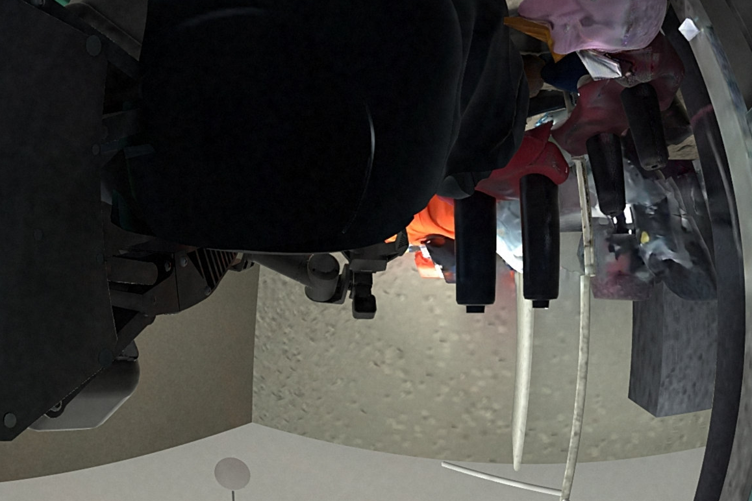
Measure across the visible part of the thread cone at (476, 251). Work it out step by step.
True span ≈ 7.7 cm
Edges: (454, 251), (496, 251)
Span in the image = 496 − 454 = 42 px
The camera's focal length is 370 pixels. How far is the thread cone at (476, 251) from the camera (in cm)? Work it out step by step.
Distance from the camera = focal length × true span ÷ span in the image = 370 × 7.7 ÷ 42 = 67.8 cm
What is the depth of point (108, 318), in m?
0.070
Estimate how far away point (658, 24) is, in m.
0.217
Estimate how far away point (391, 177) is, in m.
0.153
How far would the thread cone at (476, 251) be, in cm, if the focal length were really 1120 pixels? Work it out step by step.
Distance from the camera = focal length × true span ÷ span in the image = 1120 × 7.7 ÷ 42 = 205.3 cm
